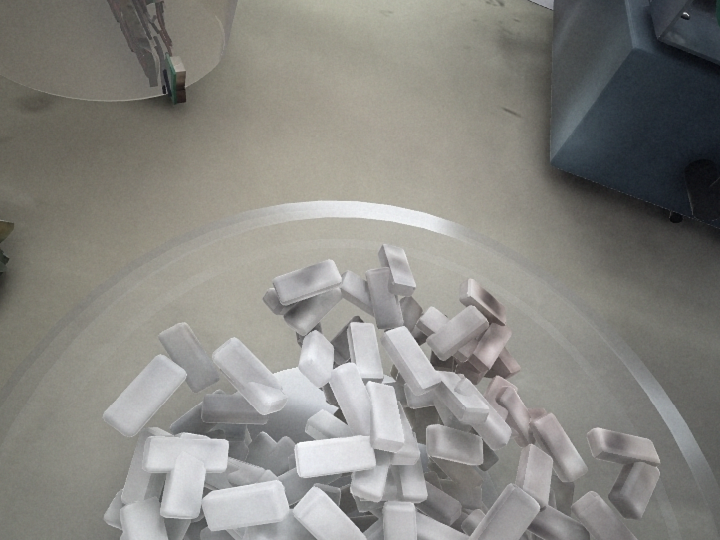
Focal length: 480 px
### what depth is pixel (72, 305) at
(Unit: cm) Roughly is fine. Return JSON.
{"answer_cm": 14}

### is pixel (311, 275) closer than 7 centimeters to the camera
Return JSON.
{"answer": false}

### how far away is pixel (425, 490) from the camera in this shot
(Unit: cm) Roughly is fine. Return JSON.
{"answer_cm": 9}

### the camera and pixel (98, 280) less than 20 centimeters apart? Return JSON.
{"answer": true}

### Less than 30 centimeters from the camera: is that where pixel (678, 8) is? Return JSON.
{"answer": true}

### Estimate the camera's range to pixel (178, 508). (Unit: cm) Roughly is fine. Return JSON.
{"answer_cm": 8}

